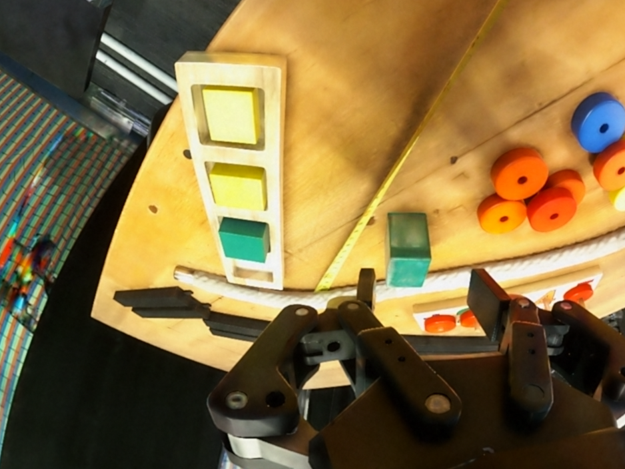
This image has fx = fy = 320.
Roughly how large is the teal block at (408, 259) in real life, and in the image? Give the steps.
Actual size ≈ 5.4 cm
Edge pixels: (408, 212), (408, 287)
Apparent size = 287 - 212 = 75 px
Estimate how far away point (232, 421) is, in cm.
6.3
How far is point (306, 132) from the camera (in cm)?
17.4
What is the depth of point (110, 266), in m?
0.322
